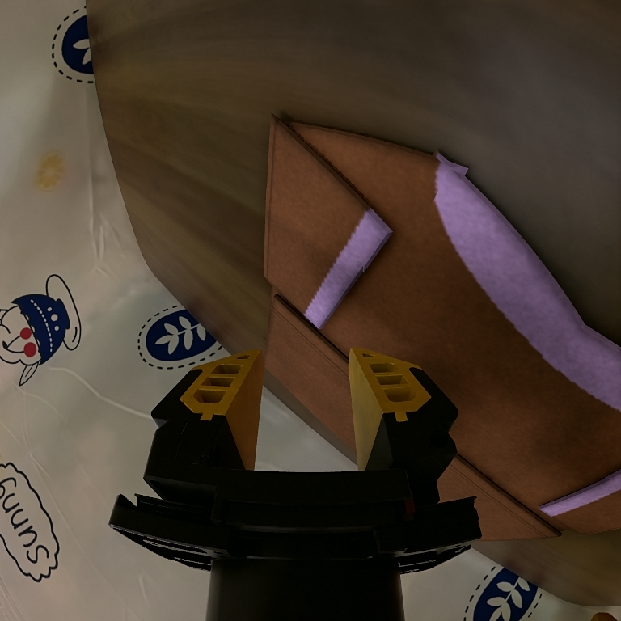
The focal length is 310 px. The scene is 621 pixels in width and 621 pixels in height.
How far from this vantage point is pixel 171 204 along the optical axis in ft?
0.96

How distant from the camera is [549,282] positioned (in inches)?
3.49

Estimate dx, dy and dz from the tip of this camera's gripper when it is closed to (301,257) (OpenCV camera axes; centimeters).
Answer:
(-0.4, -5.5, 2.6)

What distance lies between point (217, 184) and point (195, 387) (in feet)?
0.54

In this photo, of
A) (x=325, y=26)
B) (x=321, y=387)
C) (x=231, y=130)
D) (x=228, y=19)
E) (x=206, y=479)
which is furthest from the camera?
(x=321, y=387)

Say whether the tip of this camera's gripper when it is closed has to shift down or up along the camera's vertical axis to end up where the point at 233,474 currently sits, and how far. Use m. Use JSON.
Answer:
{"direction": "down", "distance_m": 0.017}

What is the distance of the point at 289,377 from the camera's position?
304 mm

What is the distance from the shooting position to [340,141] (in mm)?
118

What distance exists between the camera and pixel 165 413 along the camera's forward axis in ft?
0.28

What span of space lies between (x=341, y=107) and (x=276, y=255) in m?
0.10

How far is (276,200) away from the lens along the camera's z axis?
0.16 meters

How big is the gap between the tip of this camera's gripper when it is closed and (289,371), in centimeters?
14.7

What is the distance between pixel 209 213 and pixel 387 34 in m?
0.20

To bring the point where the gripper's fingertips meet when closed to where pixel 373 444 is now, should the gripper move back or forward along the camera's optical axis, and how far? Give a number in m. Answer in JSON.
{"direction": "back", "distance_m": 0.053}

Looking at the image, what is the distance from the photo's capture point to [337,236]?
14.8 centimetres

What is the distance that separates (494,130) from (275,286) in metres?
0.17

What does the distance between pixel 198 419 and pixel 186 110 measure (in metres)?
0.21

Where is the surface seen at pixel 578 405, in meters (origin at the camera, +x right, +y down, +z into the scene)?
(0.123, 0.044, 0.099)

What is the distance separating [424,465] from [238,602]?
6.3 cm

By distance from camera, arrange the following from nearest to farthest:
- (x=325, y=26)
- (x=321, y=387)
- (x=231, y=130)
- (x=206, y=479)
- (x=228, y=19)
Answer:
(x=206, y=479), (x=325, y=26), (x=228, y=19), (x=231, y=130), (x=321, y=387)

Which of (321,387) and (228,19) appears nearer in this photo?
(228,19)

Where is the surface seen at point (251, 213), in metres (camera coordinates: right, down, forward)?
(-0.041, -0.067, 0.204)

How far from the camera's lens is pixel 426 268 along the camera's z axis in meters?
0.13

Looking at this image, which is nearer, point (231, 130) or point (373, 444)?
point (373, 444)

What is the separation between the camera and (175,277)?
43.2cm

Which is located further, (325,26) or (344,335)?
(344,335)

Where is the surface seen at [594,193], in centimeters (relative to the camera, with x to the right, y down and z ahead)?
(9.1, -3.7, 6.4)
